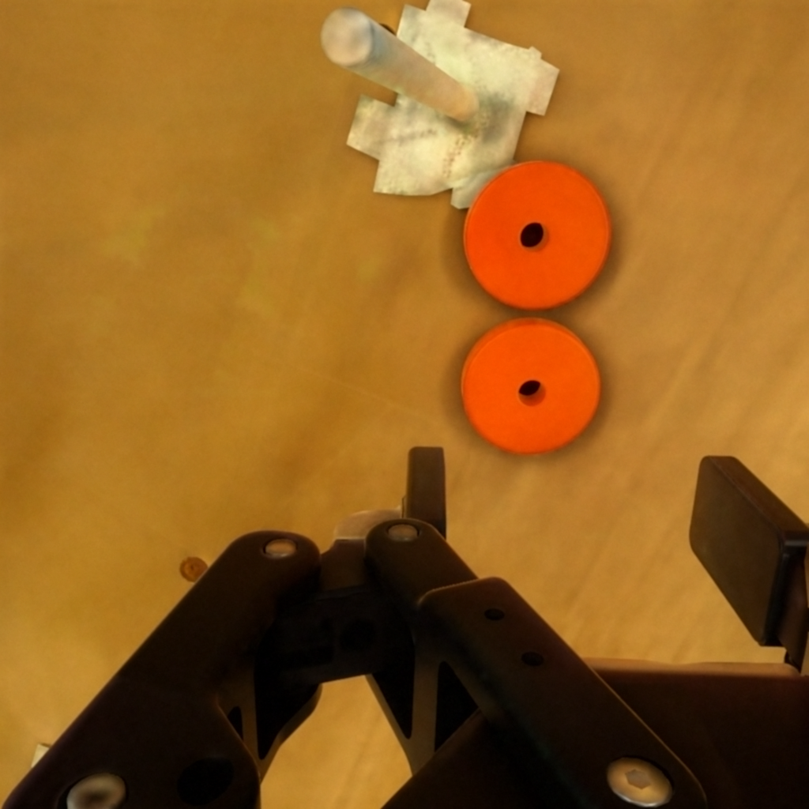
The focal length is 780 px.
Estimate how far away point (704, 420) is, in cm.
22.1
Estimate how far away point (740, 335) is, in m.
0.213
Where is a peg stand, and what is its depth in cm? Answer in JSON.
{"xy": [483, 79], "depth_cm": 19.2}
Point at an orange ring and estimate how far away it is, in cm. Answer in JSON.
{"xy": [487, 375], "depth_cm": 20.7}
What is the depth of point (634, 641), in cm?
24.4
